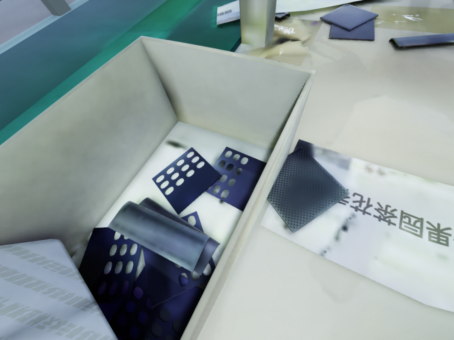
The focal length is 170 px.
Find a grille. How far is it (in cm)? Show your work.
Pixel: (310, 180)
Endpoints: (273, 208), (325, 169)
Size in the image = sqrt((325 - 273)**2 + (208 - 169)**2) = 65 px
Real size ~ 5.5 cm
Distance from the camera = focal length * real size / size in the image = 170 * 5.5 / 65 = 14.4 cm
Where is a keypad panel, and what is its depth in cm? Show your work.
Pixel: (248, 171)
Endpoints: (222, 200), (245, 154)
Size in the image = sqrt((245 - 222)**2 + (200 - 154)**2) = 51 px
Real size ~ 4.6 cm
Distance from the camera = focal length * real size / size in the image = 170 * 4.6 / 51 = 15.3 cm
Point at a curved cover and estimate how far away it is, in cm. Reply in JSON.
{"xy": [188, 243], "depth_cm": 10.9}
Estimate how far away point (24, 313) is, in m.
0.07
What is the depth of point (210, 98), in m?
0.13
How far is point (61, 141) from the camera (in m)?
0.10
